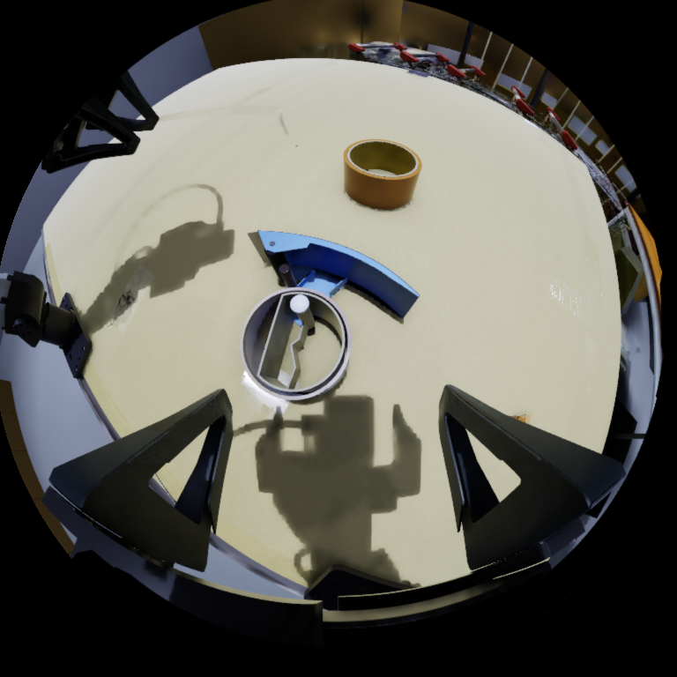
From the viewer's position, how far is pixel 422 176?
10.45 inches

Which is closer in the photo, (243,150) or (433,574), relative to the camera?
(433,574)

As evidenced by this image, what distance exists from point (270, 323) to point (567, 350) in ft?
1.160

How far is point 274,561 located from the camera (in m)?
0.163

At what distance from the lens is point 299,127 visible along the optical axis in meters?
0.307

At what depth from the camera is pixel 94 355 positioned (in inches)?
8.62

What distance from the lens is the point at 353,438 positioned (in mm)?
195

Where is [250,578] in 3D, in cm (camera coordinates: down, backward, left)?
(135.2, -78.4, 49.3)

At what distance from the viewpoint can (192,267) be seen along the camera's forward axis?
24.0 cm

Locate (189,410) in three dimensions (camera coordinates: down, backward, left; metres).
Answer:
(0.026, -0.072, 0.054)

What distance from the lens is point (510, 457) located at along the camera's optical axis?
4.8cm

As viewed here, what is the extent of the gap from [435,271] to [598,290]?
0.337 meters

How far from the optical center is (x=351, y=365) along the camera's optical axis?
20.9 centimetres

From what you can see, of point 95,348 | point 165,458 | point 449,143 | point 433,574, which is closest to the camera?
point 165,458

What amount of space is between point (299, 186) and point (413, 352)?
9.72 inches

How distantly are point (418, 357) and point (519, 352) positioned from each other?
124 millimetres

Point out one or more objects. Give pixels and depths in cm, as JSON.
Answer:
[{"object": "brown tape roll", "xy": [370, 157], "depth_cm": 24.7}, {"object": "pale hollow cylinder", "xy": [252, 338], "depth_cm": 18.4}, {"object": "blue curved panel", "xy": [310, 268], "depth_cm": 23.1}]

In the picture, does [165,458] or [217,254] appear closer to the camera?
[165,458]
